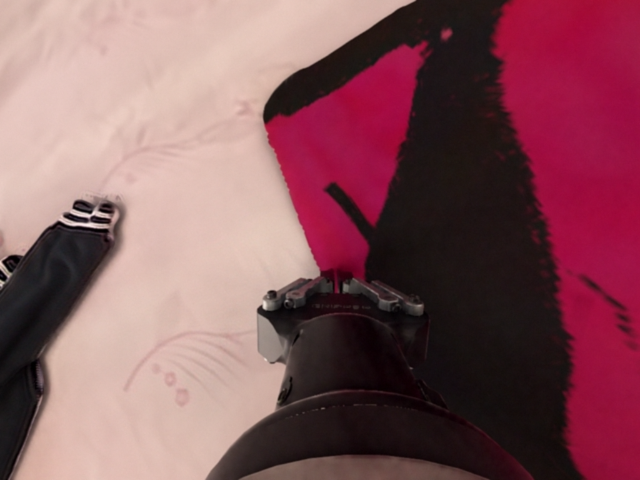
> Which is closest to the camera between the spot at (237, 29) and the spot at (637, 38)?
spot at (637, 38)
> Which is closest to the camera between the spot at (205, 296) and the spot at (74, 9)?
spot at (205, 296)
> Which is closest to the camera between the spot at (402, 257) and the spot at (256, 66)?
spot at (402, 257)
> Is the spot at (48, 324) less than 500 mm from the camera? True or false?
True
